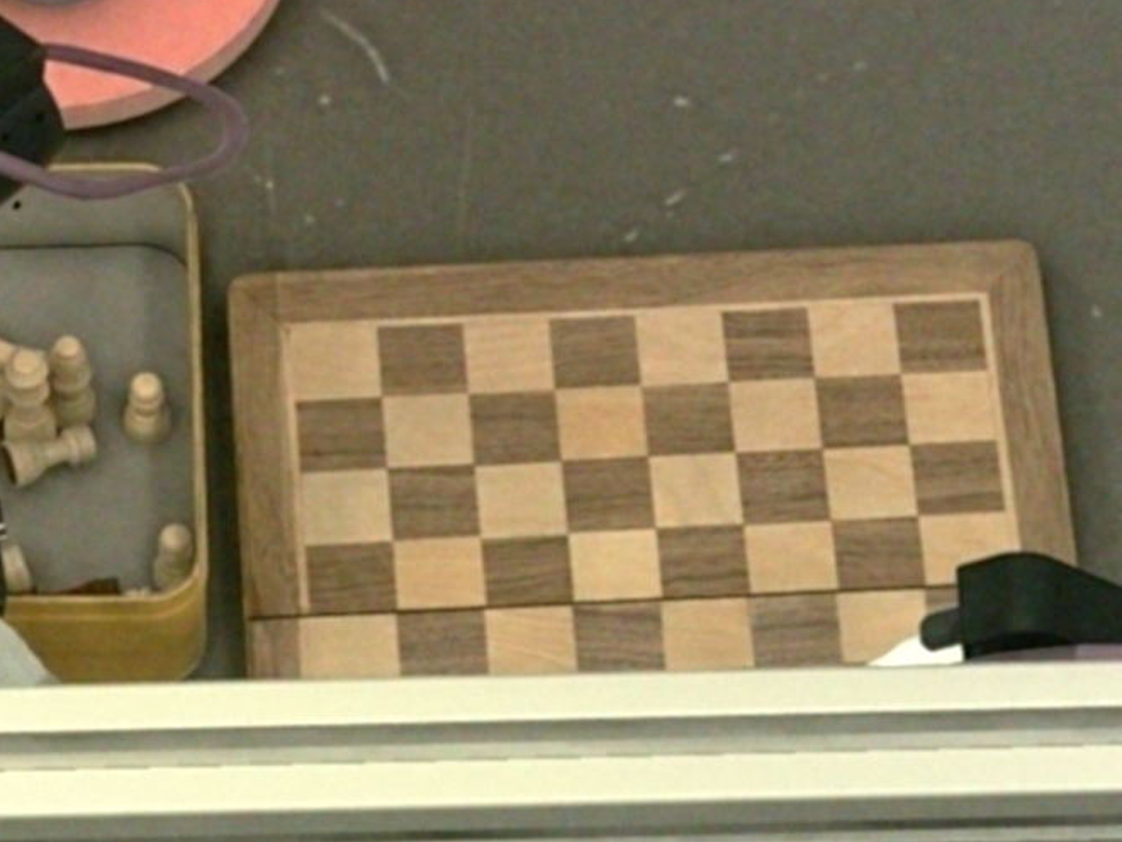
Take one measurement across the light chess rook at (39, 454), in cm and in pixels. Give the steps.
True size ~ 3.3 cm
Edge pixels: (5, 466), (93, 436)
Size in pixels = sqrt((93 - 5)**2 + (466 - 436)**2) = 93 px
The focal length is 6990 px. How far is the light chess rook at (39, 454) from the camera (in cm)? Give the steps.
Depth = focal length * true size / size in pixels = 6990 * 3.3 / 93 = 248.0 cm
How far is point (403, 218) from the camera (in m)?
2.55
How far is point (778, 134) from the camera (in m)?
2.56
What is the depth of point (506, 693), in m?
1.37
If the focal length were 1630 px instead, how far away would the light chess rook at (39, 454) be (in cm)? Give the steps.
Depth = focal length * true size / size in pixels = 1630 * 3.3 / 93 = 57.8 cm
